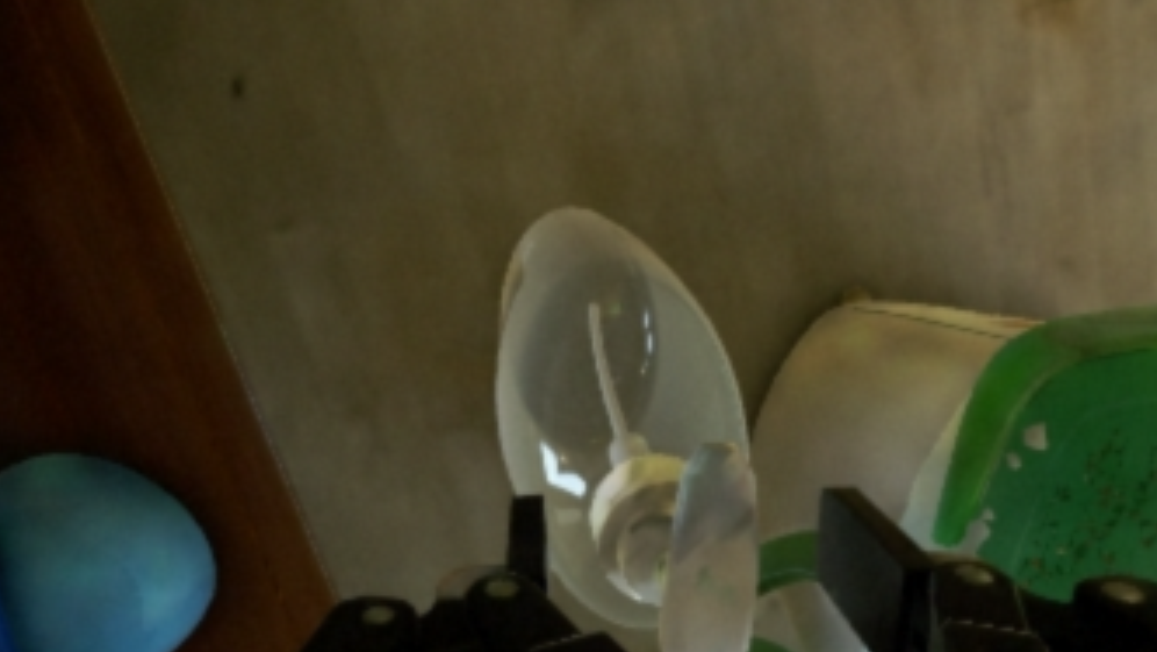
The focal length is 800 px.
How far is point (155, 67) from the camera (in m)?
0.349
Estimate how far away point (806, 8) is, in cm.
34.6
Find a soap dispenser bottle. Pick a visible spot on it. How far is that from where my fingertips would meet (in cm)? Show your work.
Where the fingertips would meet: at (677, 527), depth ≈ 17.4 cm
Soap dispenser bottle: at (611, 482), depth ≈ 17.5 cm
Ahead = object depth - fingertip depth = 17.5 - 17.4 = 0.1 cm
Right of the fingertips ≈ -1.4 cm
Down from the fingertips ≈ -0.9 cm
Distance = √(ahead² + right² + down²) = √(0.1² + (-1.4)² + (-0.9)²) = 1.7 cm
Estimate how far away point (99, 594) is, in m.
0.212
